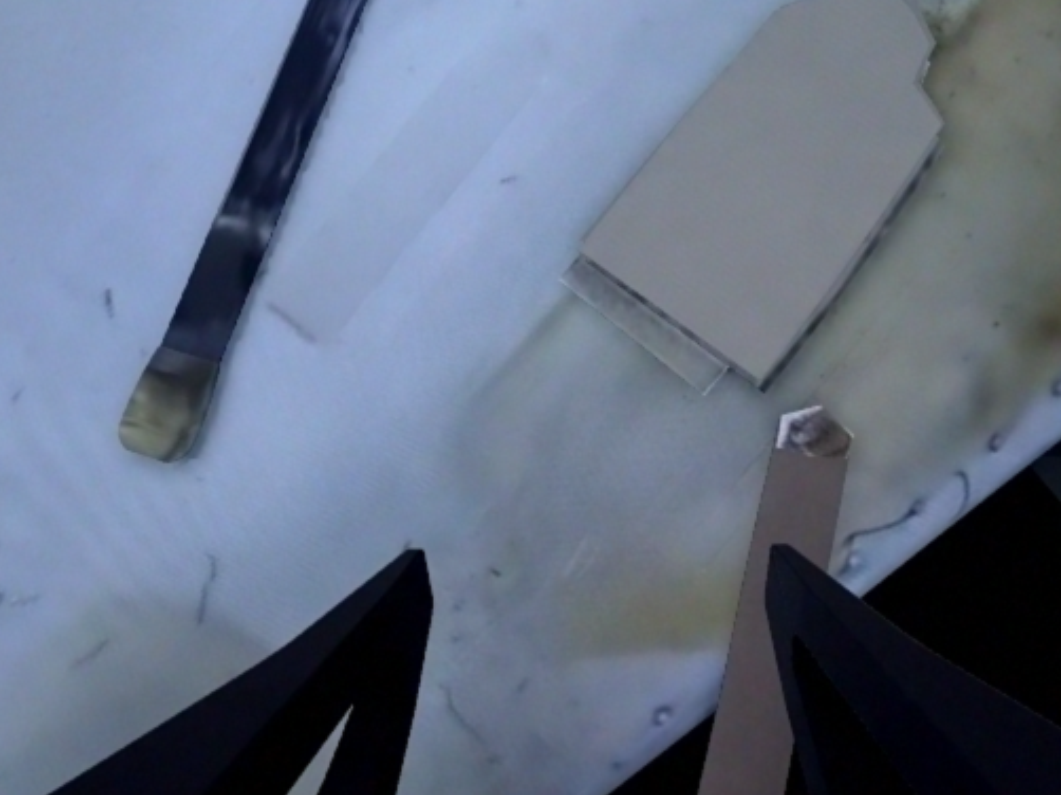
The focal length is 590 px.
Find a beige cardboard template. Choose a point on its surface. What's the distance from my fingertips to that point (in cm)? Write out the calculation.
Where the fingertips would meet: at (597, 573), depth ≈ 10.7 cm
Beige cardboard template: at (745, 246), depth ≈ 20.7 cm
Forward = object depth - fingertip depth = 20.7 - 10.7 = 10.0 cm
Right of the fingertips ≈ 5.2 cm
Down from the fingertips ≈ -7.7 cm
Straight-line distance = √(forward² + right² + down²) = √(10.0² + 5.2² + (-7.7)²) = 13.7 cm
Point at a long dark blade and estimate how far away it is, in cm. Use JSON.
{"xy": [172, 423], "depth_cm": 20.5}
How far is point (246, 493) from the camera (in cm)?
20.4
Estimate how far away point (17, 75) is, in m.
0.237
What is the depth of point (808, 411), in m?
0.199
